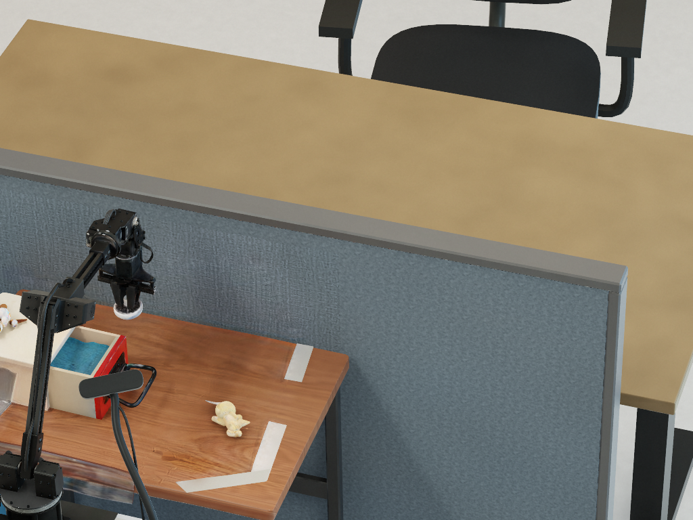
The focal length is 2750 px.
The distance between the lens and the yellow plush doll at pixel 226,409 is 4.46m.
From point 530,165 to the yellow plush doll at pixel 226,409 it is 0.95m.
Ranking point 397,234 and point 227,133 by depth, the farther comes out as point 227,133.
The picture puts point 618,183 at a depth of 5.07m.
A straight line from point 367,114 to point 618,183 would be 0.51m long.
